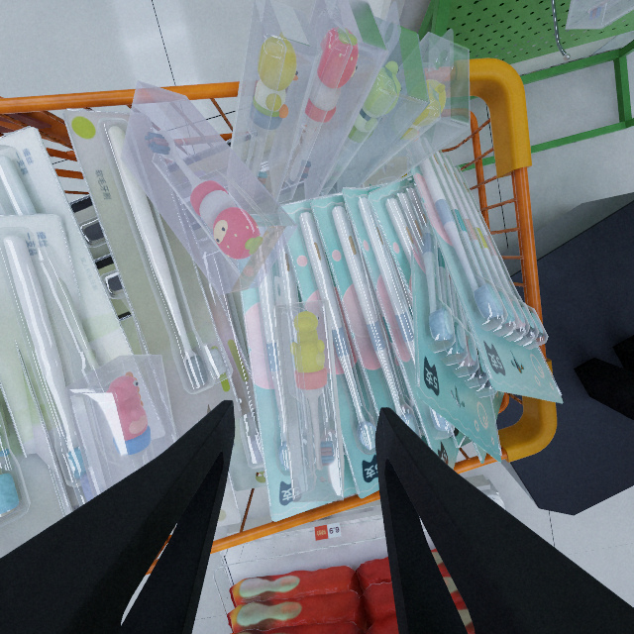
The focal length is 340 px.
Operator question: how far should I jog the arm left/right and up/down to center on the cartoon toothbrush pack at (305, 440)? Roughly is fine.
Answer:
0 centimeters to the left / 8 centimeters down
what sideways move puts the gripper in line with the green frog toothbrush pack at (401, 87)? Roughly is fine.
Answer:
5 centimeters to the right
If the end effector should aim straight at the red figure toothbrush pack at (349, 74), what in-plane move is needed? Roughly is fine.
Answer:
2 centimeters to the right / 11 centimeters up
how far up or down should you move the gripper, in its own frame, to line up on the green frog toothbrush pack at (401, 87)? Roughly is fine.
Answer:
10 centimeters up
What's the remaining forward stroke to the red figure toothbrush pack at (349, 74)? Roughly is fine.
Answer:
15 centimeters
